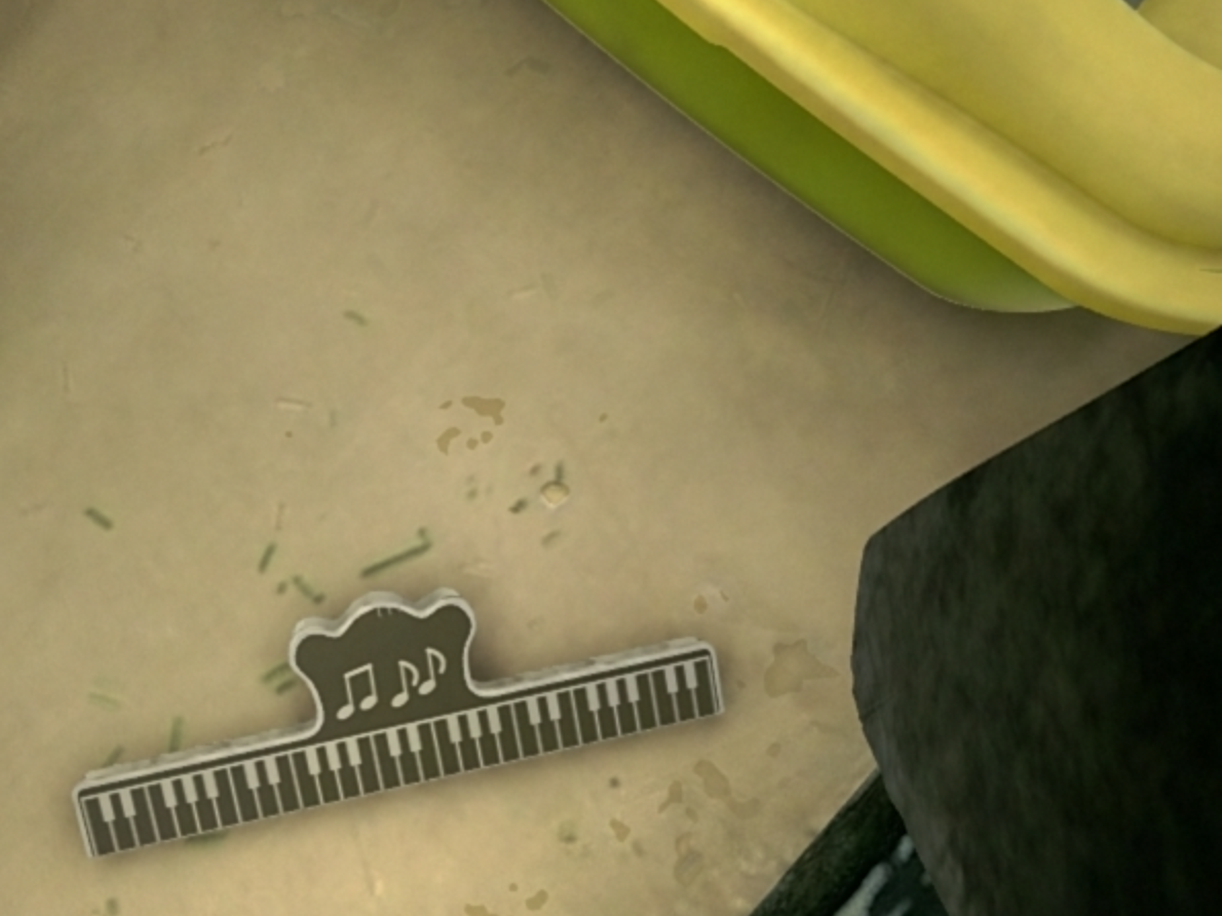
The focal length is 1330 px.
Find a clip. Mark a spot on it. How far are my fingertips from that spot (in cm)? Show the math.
Where the fingertips would meet: at (412, 498), depth ≈ 9.3 cm
Clip: at (401, 736), depth ≈ 30.0 cm
Forward = object depth - fingertip depth = 30.0 - 9.3 = 20.7 cm
Right of the fingertips ≈ -0.6 cm
Down from the fingertips ≈ 6.9 cm
Distance = √(forward² + right² + down²) = √(20.7² + (-0.6)² + 6.9²) = 21.8 cm
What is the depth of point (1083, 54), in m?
0.236
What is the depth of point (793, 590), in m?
0.321
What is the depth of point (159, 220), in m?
0.343
